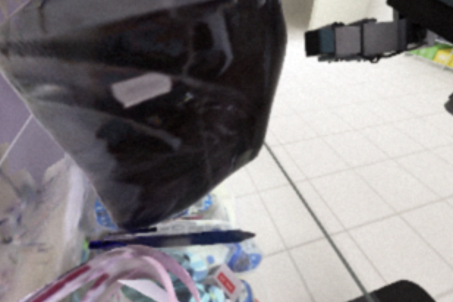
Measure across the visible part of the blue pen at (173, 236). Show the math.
Real size: about 12.8 cm
Opposite edges: (89, 240), (254, 233)
Size in the image = sqrt((254 - 89)^2 + (240 - 233)^2) = 165 px
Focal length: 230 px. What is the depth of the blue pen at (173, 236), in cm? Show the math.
Depth = focal length * real size / size in the image = 230 * 12.8 / 165 = 17.8 cm
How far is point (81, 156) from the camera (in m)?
0.14
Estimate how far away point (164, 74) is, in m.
0.11
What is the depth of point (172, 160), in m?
0.16
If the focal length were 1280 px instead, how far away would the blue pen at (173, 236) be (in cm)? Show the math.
Depth = focal length * real size / size in the image = 1280 * 12.8 / 165 = 99.3 cm
